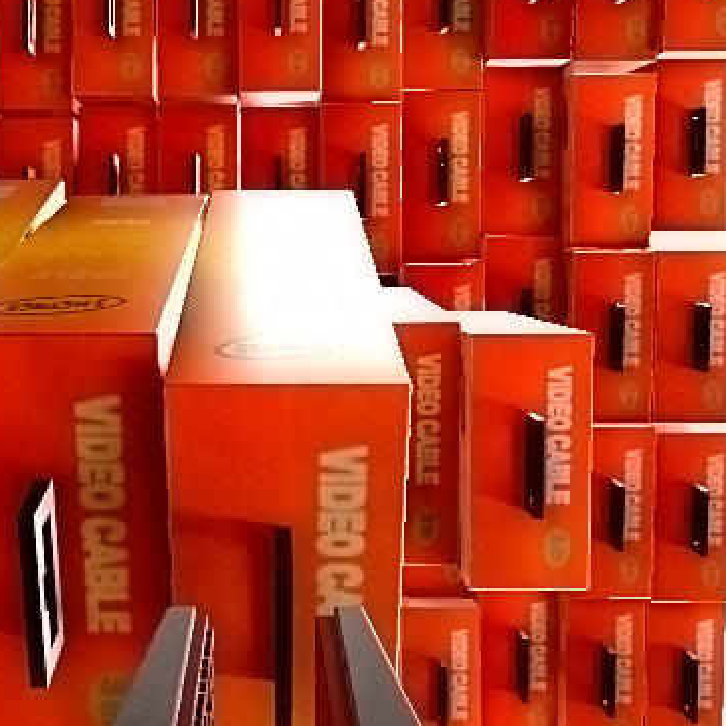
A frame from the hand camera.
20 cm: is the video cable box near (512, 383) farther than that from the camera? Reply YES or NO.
YES
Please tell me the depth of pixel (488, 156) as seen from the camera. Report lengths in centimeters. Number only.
60.8
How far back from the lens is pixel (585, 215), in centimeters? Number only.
60.3
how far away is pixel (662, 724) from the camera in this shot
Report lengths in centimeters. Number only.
63.3
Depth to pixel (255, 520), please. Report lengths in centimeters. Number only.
20.2
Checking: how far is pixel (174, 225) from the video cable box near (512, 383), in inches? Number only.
6.3
